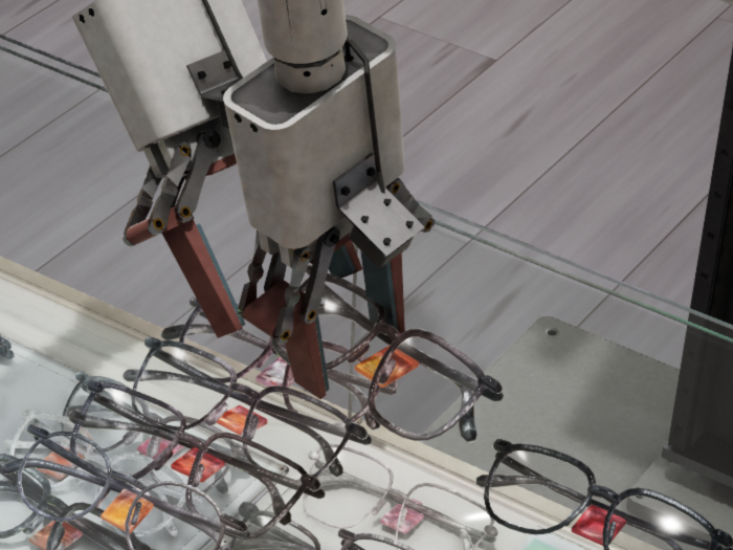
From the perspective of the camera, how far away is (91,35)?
129.5cm

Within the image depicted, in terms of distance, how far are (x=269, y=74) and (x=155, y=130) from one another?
5.09 inches

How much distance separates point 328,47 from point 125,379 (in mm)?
335

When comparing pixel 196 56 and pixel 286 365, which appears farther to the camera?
pixel 286 365

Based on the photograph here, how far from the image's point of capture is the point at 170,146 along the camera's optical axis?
129.1 cm

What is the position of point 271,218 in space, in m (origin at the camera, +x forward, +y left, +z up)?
(1.196, 0.047, 0.028)

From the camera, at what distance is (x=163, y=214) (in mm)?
1274

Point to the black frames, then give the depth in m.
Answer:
[532,496], 1.330 m

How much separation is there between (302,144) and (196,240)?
0.482 ft

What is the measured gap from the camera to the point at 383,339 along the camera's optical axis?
4.349 ft

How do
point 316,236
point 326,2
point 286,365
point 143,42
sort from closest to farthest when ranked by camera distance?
point 326,2
point 316,236
point 143,42
point 286,365

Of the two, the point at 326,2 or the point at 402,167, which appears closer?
the point at 326,2

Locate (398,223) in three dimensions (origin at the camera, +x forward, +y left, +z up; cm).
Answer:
(120.5, -1.6, 2.5)

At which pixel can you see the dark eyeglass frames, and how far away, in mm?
(191, 521), 1290 mm

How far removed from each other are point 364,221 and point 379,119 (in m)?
0.050

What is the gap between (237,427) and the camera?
1.375m

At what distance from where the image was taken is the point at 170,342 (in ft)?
4.611

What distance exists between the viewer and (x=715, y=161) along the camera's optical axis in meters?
1.928

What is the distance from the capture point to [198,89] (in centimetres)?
129.3
